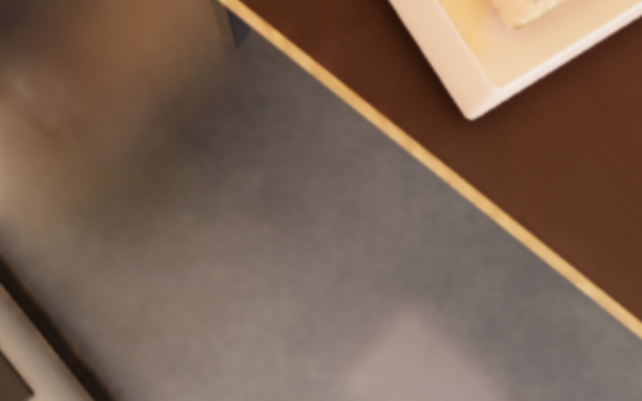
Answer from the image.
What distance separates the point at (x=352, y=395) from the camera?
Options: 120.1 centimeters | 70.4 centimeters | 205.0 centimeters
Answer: 120.1 centimeters
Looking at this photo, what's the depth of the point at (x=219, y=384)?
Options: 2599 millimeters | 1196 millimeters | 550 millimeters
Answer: 1196 millimeters
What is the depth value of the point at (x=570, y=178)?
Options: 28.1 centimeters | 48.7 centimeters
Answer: 28.1 centimeters
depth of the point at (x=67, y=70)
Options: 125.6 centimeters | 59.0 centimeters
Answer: 125.6 centimeters
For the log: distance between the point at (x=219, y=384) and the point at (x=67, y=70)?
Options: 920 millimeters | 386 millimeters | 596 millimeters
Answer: 596 millimeters
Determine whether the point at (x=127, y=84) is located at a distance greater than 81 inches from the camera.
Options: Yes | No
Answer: No
